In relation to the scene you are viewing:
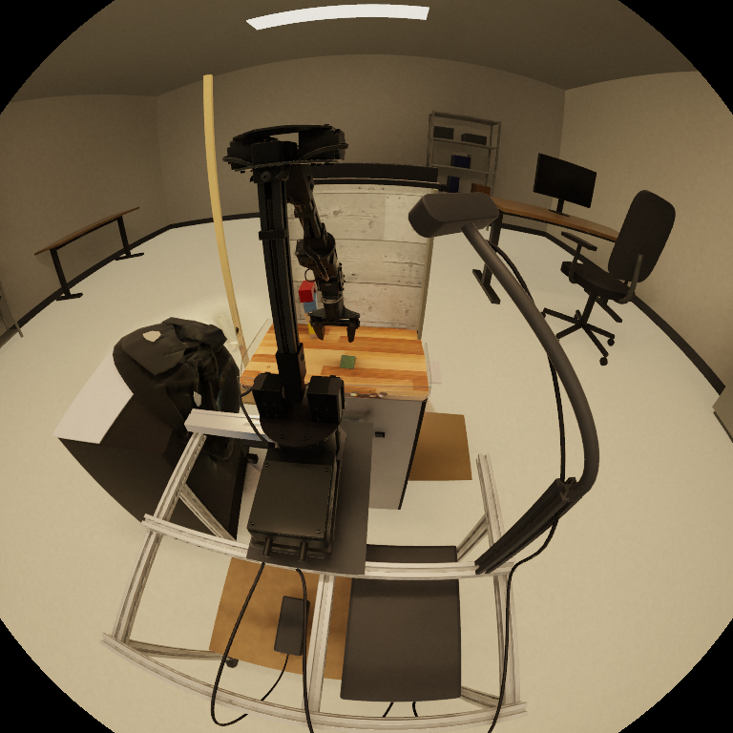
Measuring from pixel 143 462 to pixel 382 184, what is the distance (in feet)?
2.53

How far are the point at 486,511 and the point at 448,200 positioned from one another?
0.43 meters

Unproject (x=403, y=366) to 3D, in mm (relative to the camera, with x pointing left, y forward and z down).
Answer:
(-78, 650, 1)

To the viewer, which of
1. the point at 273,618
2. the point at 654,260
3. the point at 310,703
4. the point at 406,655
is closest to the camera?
the point at 310,703

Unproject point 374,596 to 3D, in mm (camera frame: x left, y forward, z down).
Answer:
(-11, 348, 324)

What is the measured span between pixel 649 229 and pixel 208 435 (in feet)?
7.07

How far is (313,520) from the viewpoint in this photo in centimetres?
29.6

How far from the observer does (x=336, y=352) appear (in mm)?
685

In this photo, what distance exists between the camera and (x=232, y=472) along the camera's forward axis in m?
0.88

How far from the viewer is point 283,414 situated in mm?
358

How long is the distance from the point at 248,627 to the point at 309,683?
41.0cm

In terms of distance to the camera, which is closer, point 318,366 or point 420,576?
point 420,576

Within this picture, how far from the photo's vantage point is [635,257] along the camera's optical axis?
116.7 cm

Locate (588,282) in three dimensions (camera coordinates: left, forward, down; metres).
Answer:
(-1.284, 1.404, -0.483)

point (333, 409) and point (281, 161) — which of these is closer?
point (281, 161)

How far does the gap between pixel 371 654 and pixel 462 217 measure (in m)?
0.50

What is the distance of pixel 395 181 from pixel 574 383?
52.8cm

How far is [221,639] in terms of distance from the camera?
1.457ft

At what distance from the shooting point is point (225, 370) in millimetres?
837

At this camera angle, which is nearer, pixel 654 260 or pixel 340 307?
pixel 340 307

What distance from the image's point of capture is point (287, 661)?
0.43 meters

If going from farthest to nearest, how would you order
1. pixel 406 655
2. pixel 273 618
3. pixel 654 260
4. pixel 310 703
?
pixel 654 260 → pixel 273 618 → pixel 406 655 → pixel 310 703

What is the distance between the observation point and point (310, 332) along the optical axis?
71.2 centimetres
